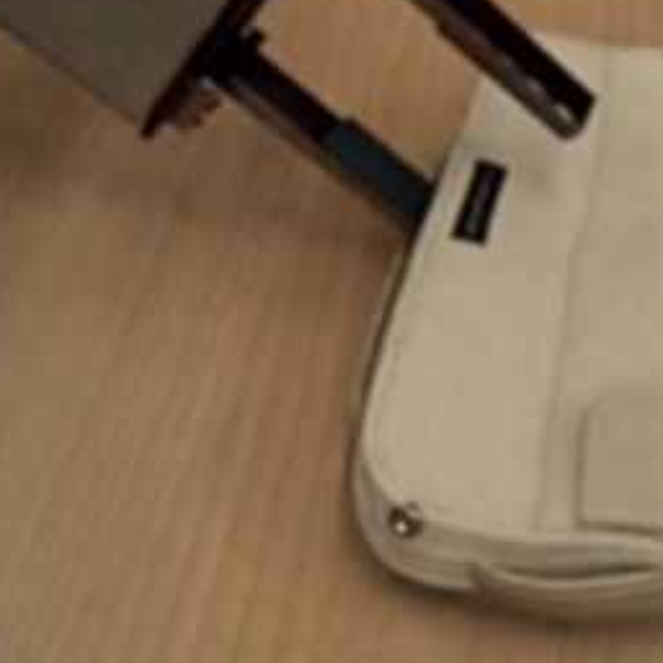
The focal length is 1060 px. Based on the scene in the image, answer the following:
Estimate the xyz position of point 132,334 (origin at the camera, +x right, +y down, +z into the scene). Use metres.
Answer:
(-0.066, 0.000, 0.370)

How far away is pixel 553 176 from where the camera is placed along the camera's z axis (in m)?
0.341

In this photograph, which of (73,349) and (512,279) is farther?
(73,349)

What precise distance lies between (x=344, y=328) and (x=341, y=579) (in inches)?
3.52

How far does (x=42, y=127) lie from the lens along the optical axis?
44.7 centimetres

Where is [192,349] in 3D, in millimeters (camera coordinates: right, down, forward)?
(-45, 5, 363)

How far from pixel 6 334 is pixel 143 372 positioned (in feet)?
0.172

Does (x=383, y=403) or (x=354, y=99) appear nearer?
(x=383, y=403)

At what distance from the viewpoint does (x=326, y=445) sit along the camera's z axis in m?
0.333

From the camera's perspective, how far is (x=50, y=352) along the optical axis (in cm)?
36.8

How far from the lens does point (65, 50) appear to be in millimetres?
348

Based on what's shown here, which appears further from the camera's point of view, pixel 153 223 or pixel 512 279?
pixel 153 223

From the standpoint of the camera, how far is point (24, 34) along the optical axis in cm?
35.0

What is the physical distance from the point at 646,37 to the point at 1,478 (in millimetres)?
315

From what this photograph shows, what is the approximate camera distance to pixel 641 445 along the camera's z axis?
0.271m

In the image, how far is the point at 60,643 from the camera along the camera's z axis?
30.2cm

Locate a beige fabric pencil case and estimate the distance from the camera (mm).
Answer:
[481,416], 285 mm

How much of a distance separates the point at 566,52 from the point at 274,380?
161mm
